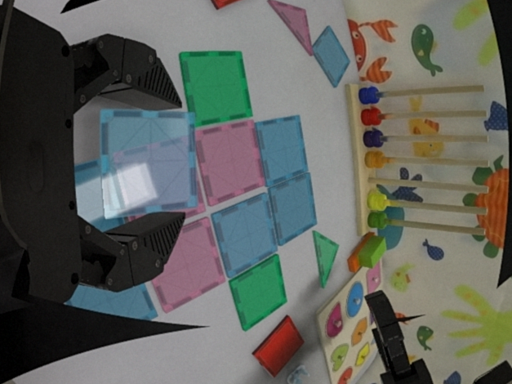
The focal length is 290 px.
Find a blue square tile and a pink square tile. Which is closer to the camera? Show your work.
Blue square tile: pixel (151, 140), depth ≈ 19.1 cm
Pink square tile: pixel (234, 153), depth ≈ 29.1 cm
Comparison: 19.1 < 29.1
Closer: blue square tile
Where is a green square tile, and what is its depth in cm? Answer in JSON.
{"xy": [213, 88], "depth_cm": 26.9}
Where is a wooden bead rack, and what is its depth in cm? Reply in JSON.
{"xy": [359, 149], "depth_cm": 45.8}
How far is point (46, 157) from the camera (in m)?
0.060
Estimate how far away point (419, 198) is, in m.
0.464
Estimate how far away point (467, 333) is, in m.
0.446
